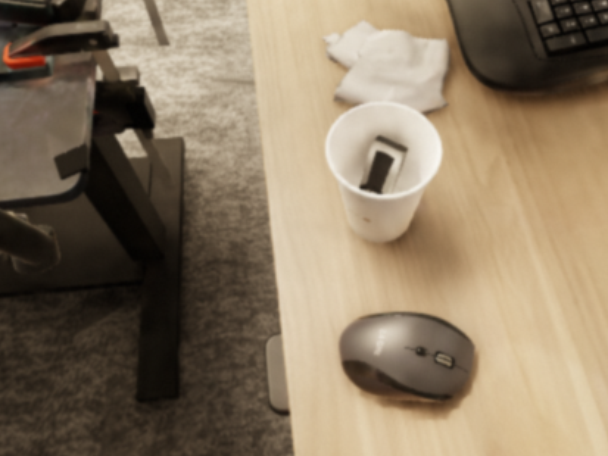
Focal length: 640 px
1. distance camera the light grey cloth seen at (421, 71)
[1] 64 cm [2] 37 cm
[1]
2. Is the surface at (28, 453) located more distant from the camera compared to the computer mouse seen at (440, 346)?
[1] No [2] Yes
[2]
3. How far away does the surface at (174, 171) sit from the point where this was shot?
[1] 403 cm [2] 145 cm [3] 204 cm [4] 287 cm
[2]
4. Could you check if the white paper cup seen at (351, 137) is closer to the camera than 100 cm?
[1] Yes [2] No
[1]
5. In this picture, how far from the camera is the surface at (464, 246)?
[1] 112 cm [2] 14 cm [3] 28 cm [4] 56 cm
[4]
